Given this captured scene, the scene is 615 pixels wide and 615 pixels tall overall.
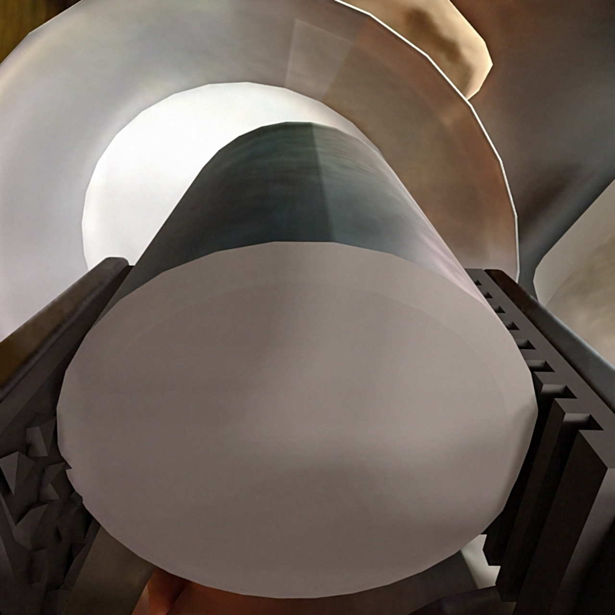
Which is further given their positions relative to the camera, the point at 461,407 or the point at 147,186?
the point at 147,186

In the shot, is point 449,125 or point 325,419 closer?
point 325,419

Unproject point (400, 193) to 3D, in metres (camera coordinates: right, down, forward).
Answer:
(0.012, -0.014, 0.061)

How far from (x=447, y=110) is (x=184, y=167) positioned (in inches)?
2.98

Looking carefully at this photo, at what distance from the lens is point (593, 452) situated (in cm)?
3.5

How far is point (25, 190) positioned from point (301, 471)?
4.85 inches

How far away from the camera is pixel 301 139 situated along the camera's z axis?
0.070 meters

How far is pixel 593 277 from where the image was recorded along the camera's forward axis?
15.3 cm

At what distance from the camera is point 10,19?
13.5 centimetres

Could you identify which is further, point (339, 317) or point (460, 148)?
point (460, 148)

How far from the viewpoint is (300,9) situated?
10.1 cm

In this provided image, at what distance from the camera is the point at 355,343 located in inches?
1.51

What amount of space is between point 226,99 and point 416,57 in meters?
0.055

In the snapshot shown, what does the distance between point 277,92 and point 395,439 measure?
11.5 cm

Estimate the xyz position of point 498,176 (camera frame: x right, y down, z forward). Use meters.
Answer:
(0.045, -0.031, 0.115)

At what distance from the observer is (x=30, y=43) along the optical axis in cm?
10.2

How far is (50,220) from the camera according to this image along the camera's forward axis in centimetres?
14.2
